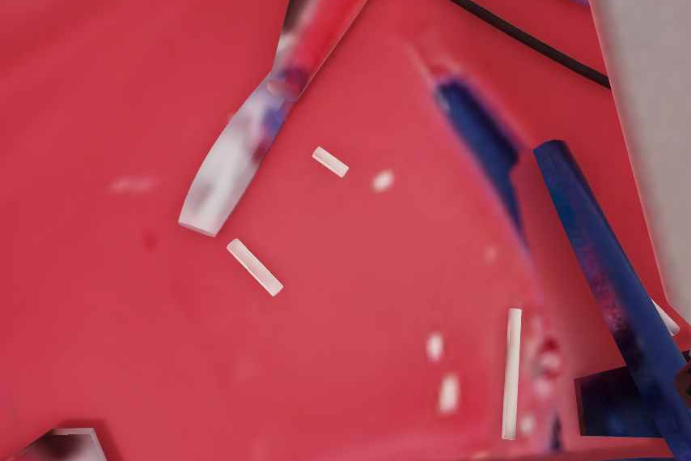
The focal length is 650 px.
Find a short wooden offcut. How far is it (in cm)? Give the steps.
Location: (515, 331)
Opposite edges: (508, 439), (514, 308)
Size in the image = sqrt((514 - 508)**2 + (439 - 308)**2) = 131 px
Actual size ~ 4.1 cm
Distance = focal length * actual size / size in the image = 650 * 4.1 / 131 = 20.3 cm
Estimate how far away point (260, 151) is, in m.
0.22
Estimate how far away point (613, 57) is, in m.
0.09
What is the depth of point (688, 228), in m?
0.09
